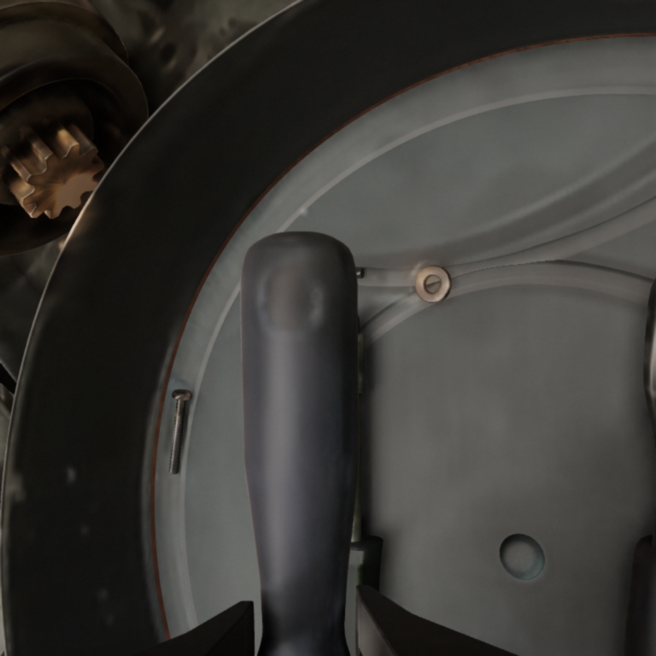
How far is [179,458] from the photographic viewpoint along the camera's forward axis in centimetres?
27.7

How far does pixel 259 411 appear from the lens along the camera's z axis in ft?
0.431

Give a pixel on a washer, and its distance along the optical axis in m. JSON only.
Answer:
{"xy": [442, 275], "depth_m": 0.219}

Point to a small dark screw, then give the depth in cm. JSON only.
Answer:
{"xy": [174, 465], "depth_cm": 27.6}

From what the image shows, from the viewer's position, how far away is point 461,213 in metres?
0.220

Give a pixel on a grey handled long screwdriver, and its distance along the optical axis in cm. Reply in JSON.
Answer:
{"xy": [302, 408], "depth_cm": 12.9}

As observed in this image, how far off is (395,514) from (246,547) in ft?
0.220

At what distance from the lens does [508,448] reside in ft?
0.687

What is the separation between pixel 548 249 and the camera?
0.672ft

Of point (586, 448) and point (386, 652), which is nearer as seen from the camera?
point (386, 652)

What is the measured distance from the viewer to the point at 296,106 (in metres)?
0.218

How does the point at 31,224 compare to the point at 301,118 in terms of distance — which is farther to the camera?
the point at 31,224

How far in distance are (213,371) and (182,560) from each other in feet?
0.257

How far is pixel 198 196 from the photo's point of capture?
0.771ft

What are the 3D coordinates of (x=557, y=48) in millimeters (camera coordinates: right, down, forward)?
(69, -84, 205)

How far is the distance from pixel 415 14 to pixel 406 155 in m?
0.053

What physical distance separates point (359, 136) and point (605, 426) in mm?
124

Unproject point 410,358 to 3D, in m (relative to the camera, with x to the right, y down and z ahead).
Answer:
(0.027, 0.010, 0.227)

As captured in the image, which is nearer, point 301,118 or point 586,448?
point 586,448

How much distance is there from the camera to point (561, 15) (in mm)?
186
